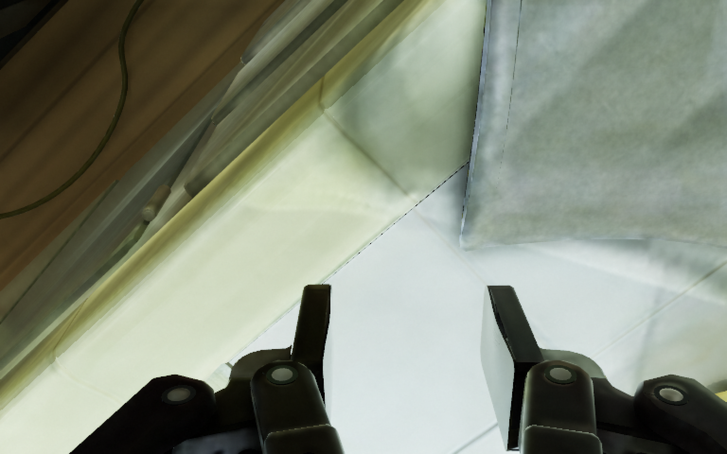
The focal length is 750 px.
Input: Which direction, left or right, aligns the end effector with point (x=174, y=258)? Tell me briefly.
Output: Looks like left.
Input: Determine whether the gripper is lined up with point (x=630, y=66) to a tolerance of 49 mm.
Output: No
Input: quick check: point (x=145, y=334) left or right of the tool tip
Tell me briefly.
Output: Left.
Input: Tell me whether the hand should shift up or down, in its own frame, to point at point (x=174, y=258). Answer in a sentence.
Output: It's down in the gripper's frame.
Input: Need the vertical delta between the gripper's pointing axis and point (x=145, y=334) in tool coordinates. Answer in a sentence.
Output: That's 68 mm down, gripper frame.
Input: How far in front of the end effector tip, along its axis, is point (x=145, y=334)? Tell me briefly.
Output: Roughly 106 mm ahead of the tips.
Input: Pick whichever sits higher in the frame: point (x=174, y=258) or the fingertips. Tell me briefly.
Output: Point (x=174, y=258) is higher in the frame.
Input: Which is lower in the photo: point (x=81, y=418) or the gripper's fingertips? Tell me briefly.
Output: In the photo, point (x=81, y=418) appears lower than the gripper's fingertips.
